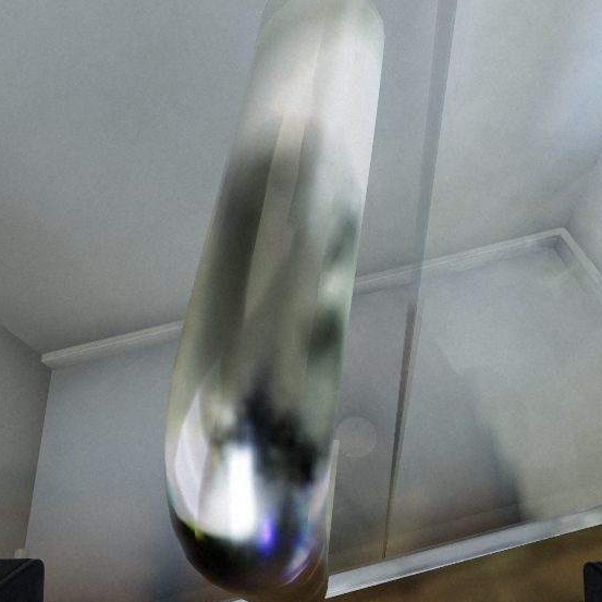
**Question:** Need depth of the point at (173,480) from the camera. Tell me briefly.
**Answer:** 49 mm or so.

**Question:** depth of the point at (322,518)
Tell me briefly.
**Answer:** Looks like 56 mm.

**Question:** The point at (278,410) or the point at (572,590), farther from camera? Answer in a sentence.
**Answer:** My answer is the point at (572,590).

